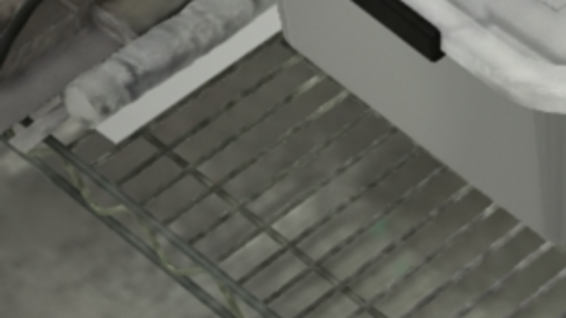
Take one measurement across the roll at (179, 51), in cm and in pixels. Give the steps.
Physical span ≈ 4.0 cm
Edges: (160, 24), (201, 83)
Apparent span = sqrt((201 - 160)^2 + (83 - 24)^2) = 72 px
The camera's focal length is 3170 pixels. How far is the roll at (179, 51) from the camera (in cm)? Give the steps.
Distance from the camera = focal length * physical span / apparent span = 3170 * 4.0 / 72 = 176.1 cm
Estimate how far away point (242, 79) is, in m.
2.004
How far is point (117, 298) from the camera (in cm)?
188.0
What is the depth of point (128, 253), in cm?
190.4
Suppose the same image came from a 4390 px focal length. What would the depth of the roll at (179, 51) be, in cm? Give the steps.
Distance from the camera = focal length * physical span / apparent span = 4390 * 4.0 / 72 = 243.9 cm
